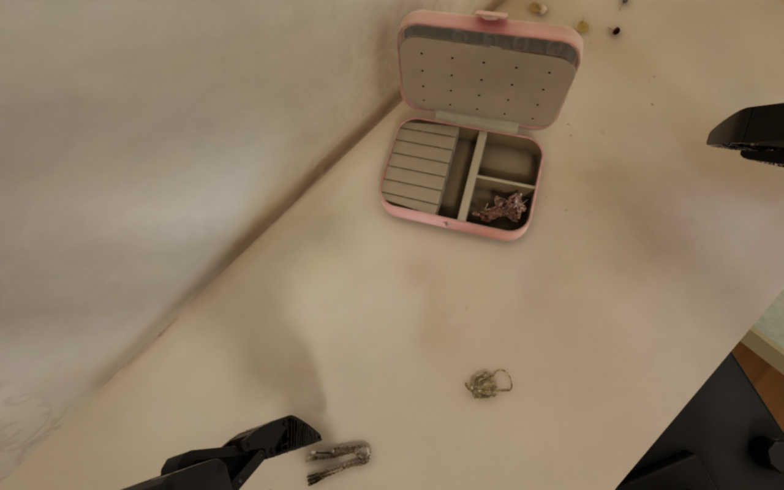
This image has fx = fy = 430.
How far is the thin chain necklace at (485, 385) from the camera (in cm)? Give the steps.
True span ≈ 4.1 cm
Edges: (470, 392), (510, 376)
Span in pixels = √((510 − 470)² + (392 − 376)²) = 43 px
Distance = focal length × true span / span in pixels = 430 × 4.1 / 43 = 41.0 cm
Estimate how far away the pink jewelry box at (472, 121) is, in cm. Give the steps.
True span ≈ 19.5 cm
Edges: (449, 228), (497, 12)
Span in pixels = √((497 − 449)² + (228 − 12)²) = 221 px
Distance = focal length × true span / span in pixels = 430 × 19.5 / 221 = 37.9 cm
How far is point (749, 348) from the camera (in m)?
1.049
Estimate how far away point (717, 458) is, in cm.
75.1
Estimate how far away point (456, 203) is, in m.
0.461
